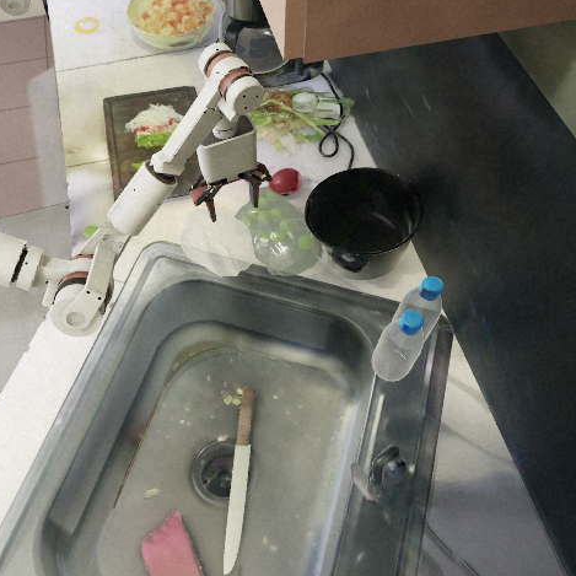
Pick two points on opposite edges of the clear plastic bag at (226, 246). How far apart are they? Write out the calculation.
Real span: about 13.4 cm
Endpoints: (186, 226), (252, 259)
Span in the image = sqrt((252 - 186)^2 + (259 - 226)^2) = 74 px
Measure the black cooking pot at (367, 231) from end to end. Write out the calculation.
Real span: about 21.3 cm
Endpoints: (334, 272), (385, 169)
Span in the image = sqrt((385 - 334)^2 + (272 - 169)^2) = 115 px
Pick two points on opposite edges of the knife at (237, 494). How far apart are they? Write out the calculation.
Real span: about 30.3 cm
Endpoints: (229, 572), (249, 386)
Span in the image = sqrt((249 - 229)^2 + (572 - 386)^2) = 187 px
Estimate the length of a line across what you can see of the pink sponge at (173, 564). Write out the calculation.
Real span: about 8.0 cm
Endpoints: (148, 573), (197, 557)
Span in the image = sqrt((197 - 148)^2 + (573 - 557)^2) = 52 px
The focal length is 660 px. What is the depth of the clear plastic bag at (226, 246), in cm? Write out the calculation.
Depth = focal length * real span / span in the image = 660 * 13.4 / 74 = 119.5 cm
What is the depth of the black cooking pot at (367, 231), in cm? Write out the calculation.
Depth = focal length * real span / span in the image = 660 * 21.3 / 115 = 122.2 cm
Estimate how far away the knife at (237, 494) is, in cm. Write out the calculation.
Depth = focal length * real span / span in the image = 660 * 30.3 / 187 = 106.9 cm
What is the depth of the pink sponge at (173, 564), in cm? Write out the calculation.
Depth = focal length * real span / span in the image = 660 * 8.0 / 52 = 101.5 cm
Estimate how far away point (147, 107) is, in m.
1.458
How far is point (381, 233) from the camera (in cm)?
124.4
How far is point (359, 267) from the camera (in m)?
1.082
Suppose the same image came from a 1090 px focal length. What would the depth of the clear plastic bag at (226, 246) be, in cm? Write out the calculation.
Depth = focal length * real span / span in the image = 1090 * 13.4 / 74 = 197.4 cm
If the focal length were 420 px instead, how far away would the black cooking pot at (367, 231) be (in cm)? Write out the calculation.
Depth = focal length * real span / span in the image = 420 * 21.3 / 115 = 77.8 cm
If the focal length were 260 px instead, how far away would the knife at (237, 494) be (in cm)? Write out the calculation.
Depth = focal length * real span / span in the image = 260 * 30.3 / 187 = 42.1 cm
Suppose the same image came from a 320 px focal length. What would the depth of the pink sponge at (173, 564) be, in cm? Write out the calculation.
Depth = focal length * real span / span in the image = 320 * 8.0 / 52 = 49.2 cm
